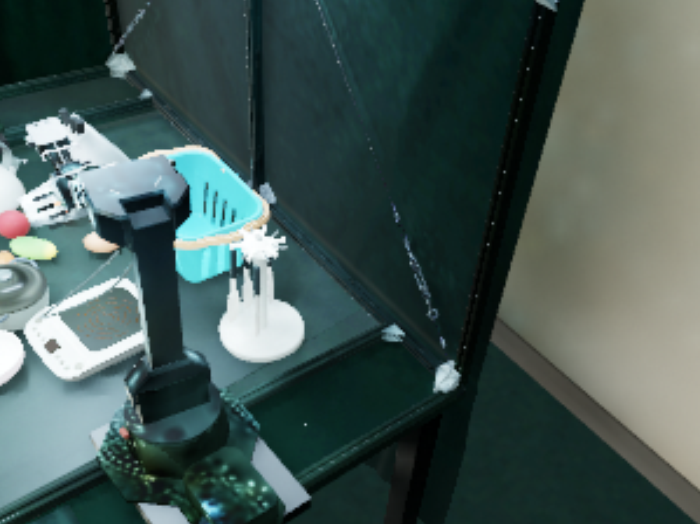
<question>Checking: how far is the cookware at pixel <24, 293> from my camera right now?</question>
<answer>1.26 m</answer>
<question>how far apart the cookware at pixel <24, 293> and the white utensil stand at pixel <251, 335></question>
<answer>0.35 m</answer>
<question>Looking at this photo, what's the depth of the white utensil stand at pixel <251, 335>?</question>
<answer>1.29 m</answer>
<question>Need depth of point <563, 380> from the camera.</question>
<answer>2.16 m</answer>
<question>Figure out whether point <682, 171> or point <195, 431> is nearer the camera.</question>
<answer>Point <195, 431></answer>
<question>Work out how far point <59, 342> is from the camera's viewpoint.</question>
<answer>1.24 m</answer>
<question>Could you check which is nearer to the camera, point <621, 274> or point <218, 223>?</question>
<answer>Point <218, 223></answer>
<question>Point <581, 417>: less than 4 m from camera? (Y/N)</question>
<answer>Y</answer>
